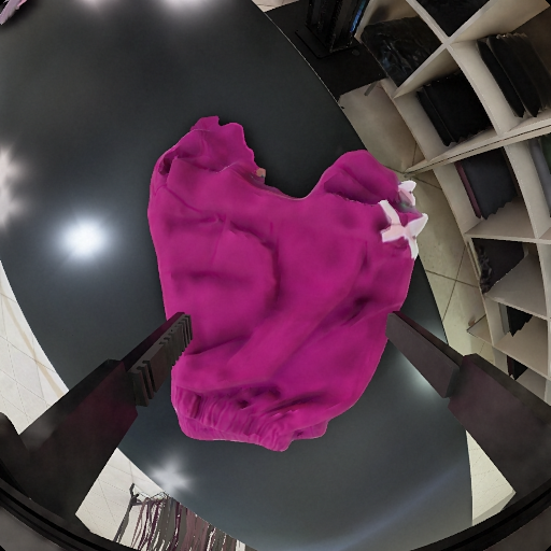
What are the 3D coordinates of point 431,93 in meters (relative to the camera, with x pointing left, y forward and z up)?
(-0.597, 0.728, 0.700)

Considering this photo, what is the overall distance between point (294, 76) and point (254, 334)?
0.555 ft

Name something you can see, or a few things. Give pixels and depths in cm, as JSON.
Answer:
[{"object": "magenta garment", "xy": [252, 361], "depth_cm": 14.2}, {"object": "black folded garments", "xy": [517, 103], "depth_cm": 41.3}]

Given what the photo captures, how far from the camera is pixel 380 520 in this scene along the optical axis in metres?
0.23

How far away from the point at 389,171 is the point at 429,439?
9.74 inches

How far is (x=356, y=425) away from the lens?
0.627 feet

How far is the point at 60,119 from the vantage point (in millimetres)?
144

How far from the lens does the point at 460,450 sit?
204mm

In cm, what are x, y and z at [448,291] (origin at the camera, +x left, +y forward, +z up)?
(-92.5, 121.6, -8.4)

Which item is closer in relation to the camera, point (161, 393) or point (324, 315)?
point (324, 315)

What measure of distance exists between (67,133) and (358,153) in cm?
21.9

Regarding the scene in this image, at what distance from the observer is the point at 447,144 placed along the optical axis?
81.8cm

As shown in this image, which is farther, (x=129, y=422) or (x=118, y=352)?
(x=118, y=352)

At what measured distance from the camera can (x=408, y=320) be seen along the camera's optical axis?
10.5cm

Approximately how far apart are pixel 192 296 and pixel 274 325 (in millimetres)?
52

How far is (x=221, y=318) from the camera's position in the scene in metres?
0.16

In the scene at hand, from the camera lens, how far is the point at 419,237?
117.1 cm
